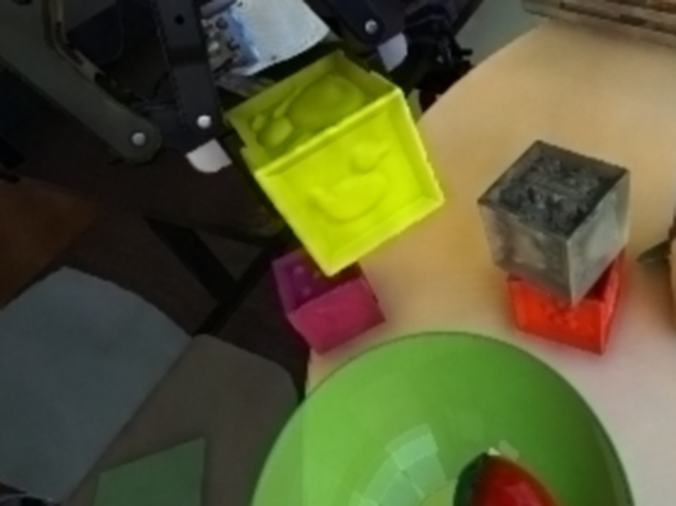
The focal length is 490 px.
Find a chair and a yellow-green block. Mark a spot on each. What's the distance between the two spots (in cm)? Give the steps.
Chair: at (100, 393), depth ≈ 110.2 cm
Yellow-green block: at (345, 194), depth ≈ 17.4 cm
Gap across the image ≈ 76.4 cm
Depth gap = 110.2 - 17.4 = 92.8 cm
Straight-line distance = sqrt(gap across the image^2 + depth gap^2) = sqrt(76.4^2 + 92.8^2) = 120.2 cm
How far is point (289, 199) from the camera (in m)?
0.165
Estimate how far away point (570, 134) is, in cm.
43.7
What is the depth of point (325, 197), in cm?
17.2
